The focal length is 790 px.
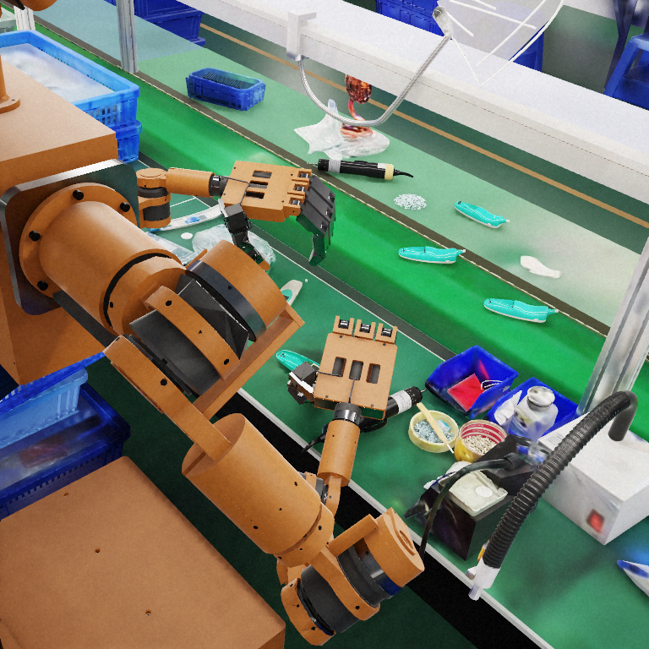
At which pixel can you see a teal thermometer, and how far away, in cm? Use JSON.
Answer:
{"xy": [430, 252], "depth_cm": 180.3}

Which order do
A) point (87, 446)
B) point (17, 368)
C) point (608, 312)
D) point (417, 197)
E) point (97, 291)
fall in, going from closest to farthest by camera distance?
point (97, 291), point (17, 368), point (608, 312), point (87, 446), point (417, 197)

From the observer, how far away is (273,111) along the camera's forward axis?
2453 millimetres

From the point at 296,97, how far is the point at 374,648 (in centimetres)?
167.0

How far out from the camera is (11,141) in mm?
850

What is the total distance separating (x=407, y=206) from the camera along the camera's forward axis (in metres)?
2.013

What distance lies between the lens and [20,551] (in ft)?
5.297

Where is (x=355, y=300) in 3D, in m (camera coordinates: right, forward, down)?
(0.065, 1.665, -0.051)

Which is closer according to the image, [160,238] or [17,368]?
[17,368]

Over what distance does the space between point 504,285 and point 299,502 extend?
109.5 centimetres

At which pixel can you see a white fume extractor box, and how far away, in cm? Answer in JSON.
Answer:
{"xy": [585, 482], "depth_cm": 117.6}

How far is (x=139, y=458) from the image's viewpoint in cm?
225.1

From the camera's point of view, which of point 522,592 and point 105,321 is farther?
point 522,592

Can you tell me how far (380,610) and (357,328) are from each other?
92.1 cm

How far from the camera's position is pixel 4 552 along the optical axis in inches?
63.38

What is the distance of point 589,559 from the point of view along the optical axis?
1.172 metres

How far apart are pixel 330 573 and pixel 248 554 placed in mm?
1250

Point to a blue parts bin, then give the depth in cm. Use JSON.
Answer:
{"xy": [465, 362], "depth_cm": 146.0}

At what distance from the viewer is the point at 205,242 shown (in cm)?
170.6

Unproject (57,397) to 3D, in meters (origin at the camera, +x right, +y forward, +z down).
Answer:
(-0.636, 1.886, 0.174)
